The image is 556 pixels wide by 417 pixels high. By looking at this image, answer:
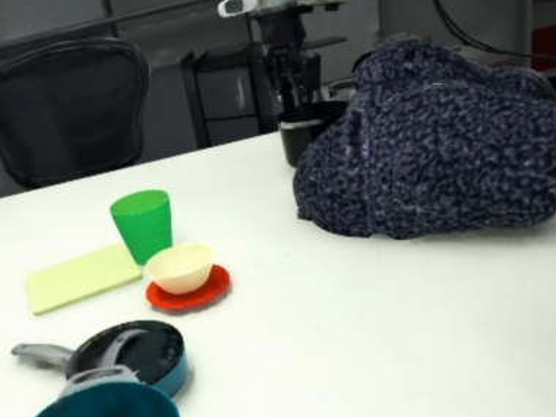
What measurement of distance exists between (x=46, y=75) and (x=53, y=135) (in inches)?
6.77

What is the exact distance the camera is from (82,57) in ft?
5.931

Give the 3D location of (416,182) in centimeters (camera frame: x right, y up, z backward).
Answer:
(14.9, 2.8, -72.2)

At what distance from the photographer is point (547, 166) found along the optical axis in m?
0.673

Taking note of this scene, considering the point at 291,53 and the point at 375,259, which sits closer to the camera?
the point at 375,259

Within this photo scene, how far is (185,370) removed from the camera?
0.561 meters

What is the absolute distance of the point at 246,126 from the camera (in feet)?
8.842

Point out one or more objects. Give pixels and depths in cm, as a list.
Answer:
- green cup [142,214]: 75.3 cm
- pale yellow rectangular slab [59,278]: 78.5 cm
- dark blue cloth [448,147]: 71.0 cm

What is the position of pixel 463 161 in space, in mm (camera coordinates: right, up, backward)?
(191, 48, -698)

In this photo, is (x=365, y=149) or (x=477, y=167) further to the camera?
(x=365, y=149)

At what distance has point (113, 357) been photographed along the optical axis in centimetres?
54.2

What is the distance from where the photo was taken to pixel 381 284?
679 millimetres

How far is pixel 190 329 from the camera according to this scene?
64.9cm

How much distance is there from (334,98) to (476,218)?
433 mm

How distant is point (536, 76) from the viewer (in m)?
0.853

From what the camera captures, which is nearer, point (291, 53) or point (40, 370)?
point (40, 370)

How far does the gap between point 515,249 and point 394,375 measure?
24.1cm

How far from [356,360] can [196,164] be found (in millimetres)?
639
